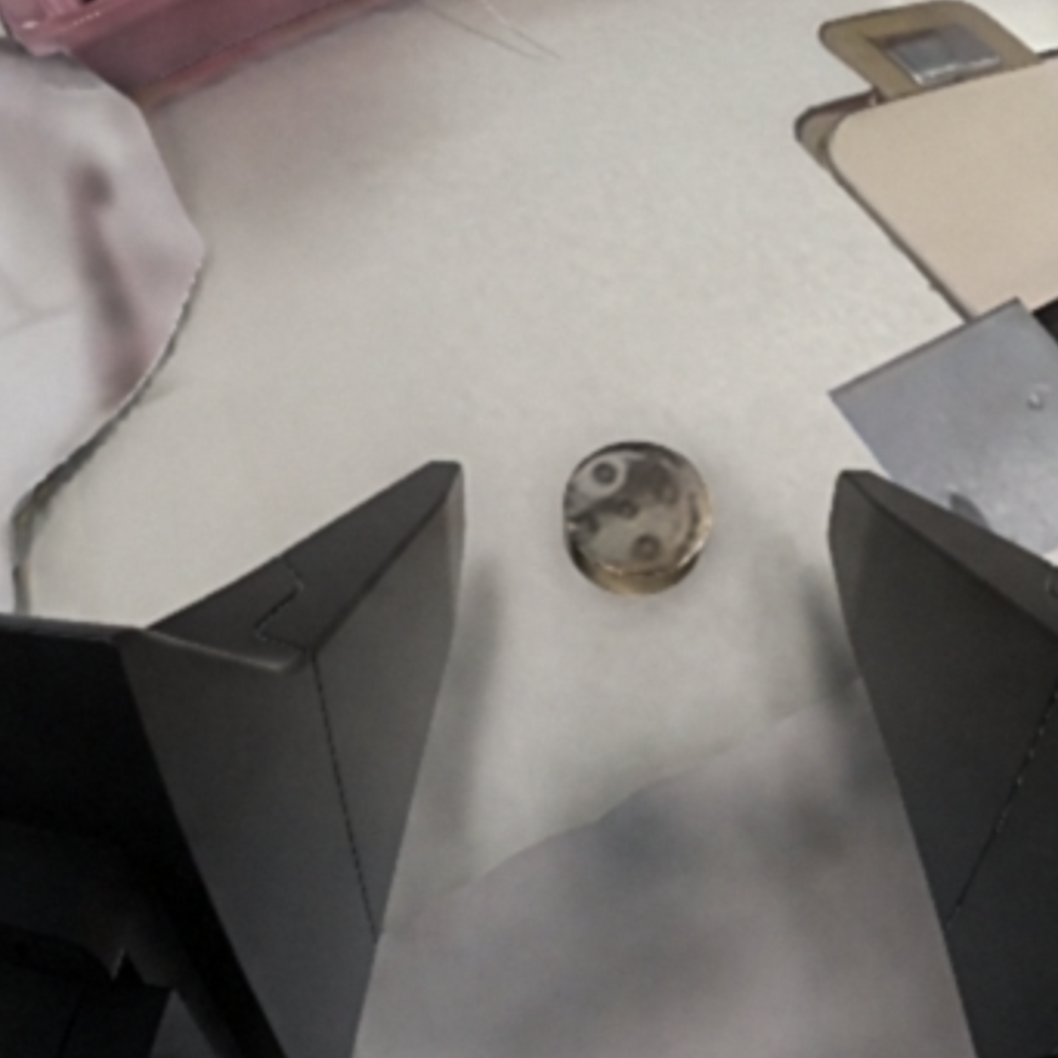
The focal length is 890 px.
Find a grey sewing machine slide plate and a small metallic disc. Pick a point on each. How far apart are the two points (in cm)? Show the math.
Grey sewing machine slide plate: pixel (969, 422), depth: about 14.8 cm
Small metallic disc: pixel (635, 490), depth: about 13.0 cm
Difference in the image plane: about 6.1 cm
Depth difference = 14.8 - 13.0 = 1.8 cm
Distance = sqrt(difference in the image plane^2 + depth difference^2) = sqrt(6.1^2 + 1.8^2) = 6.4 cm
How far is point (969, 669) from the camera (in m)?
0.075
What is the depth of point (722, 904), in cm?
10.7
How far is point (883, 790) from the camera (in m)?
0.115
